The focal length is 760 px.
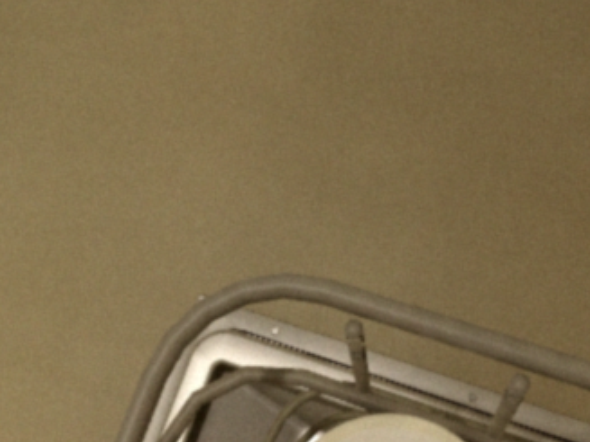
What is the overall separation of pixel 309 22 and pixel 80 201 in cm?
32.6

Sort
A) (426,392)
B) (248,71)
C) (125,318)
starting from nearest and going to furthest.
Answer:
1. (426,392)
2. (125,318)
3. (248,71)

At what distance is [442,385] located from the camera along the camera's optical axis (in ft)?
1.927

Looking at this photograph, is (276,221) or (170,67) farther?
(170,67)

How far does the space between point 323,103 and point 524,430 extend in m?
0.442

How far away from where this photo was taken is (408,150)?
0.817 m

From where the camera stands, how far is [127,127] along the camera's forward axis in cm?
89.2

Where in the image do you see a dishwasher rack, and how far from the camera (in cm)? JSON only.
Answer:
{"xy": [367, 307], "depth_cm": 15.9}

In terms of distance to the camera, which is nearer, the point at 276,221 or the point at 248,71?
the point at 276,221

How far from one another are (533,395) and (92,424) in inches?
17.72

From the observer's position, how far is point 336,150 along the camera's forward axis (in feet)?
2.734

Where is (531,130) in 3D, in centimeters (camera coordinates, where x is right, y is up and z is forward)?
(25.0, 9.5, 79.7)

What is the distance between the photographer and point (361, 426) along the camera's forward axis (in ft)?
0.617

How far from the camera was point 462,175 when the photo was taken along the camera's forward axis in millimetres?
797

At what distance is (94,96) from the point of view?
2.994 feet

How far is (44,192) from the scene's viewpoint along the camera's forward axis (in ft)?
2.911

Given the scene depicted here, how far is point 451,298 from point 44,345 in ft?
1.431

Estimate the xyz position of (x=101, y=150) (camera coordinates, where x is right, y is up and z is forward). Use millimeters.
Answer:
(-215, 77, 889)
